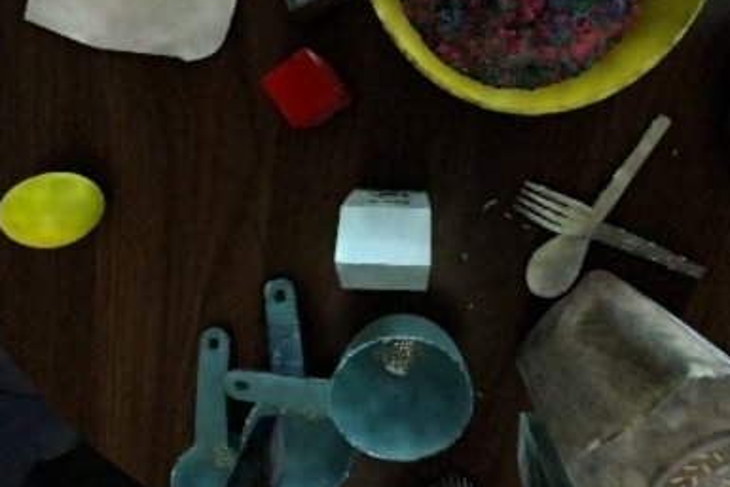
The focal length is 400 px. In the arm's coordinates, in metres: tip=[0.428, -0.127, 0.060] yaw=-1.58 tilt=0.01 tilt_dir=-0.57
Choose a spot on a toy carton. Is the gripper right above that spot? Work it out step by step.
Toy carton: at (383, 230)
Spot straight below the gripper: (404, 285)
Gap right in the image ≈ -0.011 m
Gap up in the image ≈ 0.034 m
Image right, in the arm's axes = (cos(yaw), sin(yaw)) = (cos(-1.58), sin(-1.58)) = (-0.009, -1.000)
Image up, in the arm's axes = (-sin(yaw), cos(yaw)) = (1.000, -0.009)
Move = gap right · image right + gap up · image up = -0.011 · (-0.009, -1.000) + 0.034 · (1.000, -0.009) = (0.034, 0.011) m
Target = tip + move = (0.428, -0.127) + (0.034, 0.011) = (0.462, -0.116) m
Distance to move = √(0.034² + 0.011²) = 0.036 m
Lined up (within 0.02 m)? 0.036 ≥ 0.02, so no
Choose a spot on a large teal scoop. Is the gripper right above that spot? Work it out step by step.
Large teal scoop: at (419, 364)
Spot straight below the gripper: (404, 285)
Gap right in the image ≈ 0.011 m
Gap up in the image ≈ -0.092 m
Image right, in the arm's axes = (cos(yaw), sin(yaw)) = (cos(-1.58), sin(-1.58)) = (-0.009, -1.000)
Image up, in the arm's axes = (-sin(yaw), cos(yaw)) = (1.000, -0.009)
Move = gap right · image right + gap up · image up = 0.011 · (-0.009, -1.000) + (-0.092) · (1.000, -0.009) = (-0.092, -0.010) m
Target = tip + move = (0.428, -0.127) + (-0.092, -0.010) = (0.336, -0.137) m
Distance to move = √((-0.092)² + (-0.010)²) = 0.093 m
Lined up (within 0.02 m)? 0.093 ≥ 0.02, so no
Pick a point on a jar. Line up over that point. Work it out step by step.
Jar: at (679, 448)
Spot straight below the gripper: (404, 285)
Gap right in the image ≈ 0.117 m
Gap up in the image ≈ -0.043 m
Image right, in the arm's axes = (cos(yaw), sin(yaw)) = (cos(-1.58), sin(-1.58)) = (-0.009, -1.000)
Image up, in the arm's axes = (-sin(yaw), cos(yaw)) = (1.000, -0.009)
Move = gap right · image right + gap up · image up = 0.117 · (-0.009, -1.000) + (-0.043) · (1.000, -0.009) = (-0.044, -0.117) m
Target = tip + move = (0.428, -0.127) + (-0.044, -0.117) = (0.384, -0.244) m
Distance to move = √((-0.044)² + (-0.117)²) = 0.125 m
Lined up already (within 0.02 m)? 0.125 ≥ 0.02, so no
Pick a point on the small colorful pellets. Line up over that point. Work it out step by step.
Small colorful pellets: at (594, 18)
Spot straight below the gripper: (404, 285)
Gap right in the image ≈ 0.105 m
Gap up in the image ≈ 0.147 m
Image right, in the arm's axes = (cos(yaw), sin(yaw)) = (cos(-1.58), sin(-1.58)) = (-0.009, -1.000)
Image up, in the arm's axes = (-sin(yaw), cos(yaw)) = (1.000, -0.009)
Move = gap right · image right + gap up · image up = 0.105 · (-0.009, -1.000) + 0.147 · (1.000, -0.009) = (0.146, -0.106) m
Target = tip + move = (0.428, -0.127) + (0.146, -0.106) = (0.574, -0.233) m
Distance to move = √(0.146² + (-0.106)²) = 0.180 m
Lined up already (within 0.02 m)? 0.180 ≥ 0.02, so no
